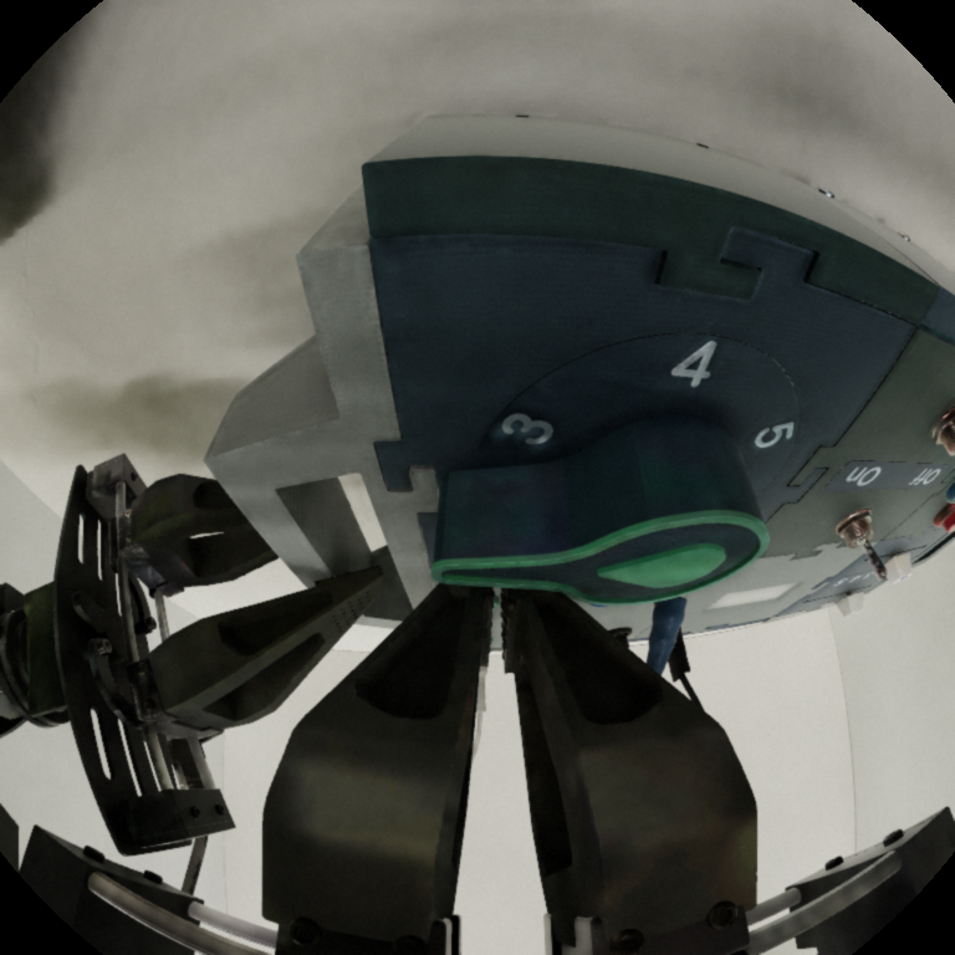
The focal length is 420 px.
end effector tip to the point at x=785, y=580 distance - 14.7cm
end effector to the point at x=660, y=82 axial - 4.9cm
end effector tip to the point at x=285, y=499 distance - 5.4cm
sideways offset of the point at x=660, y=82 from fingertips - 4.7cm to the right
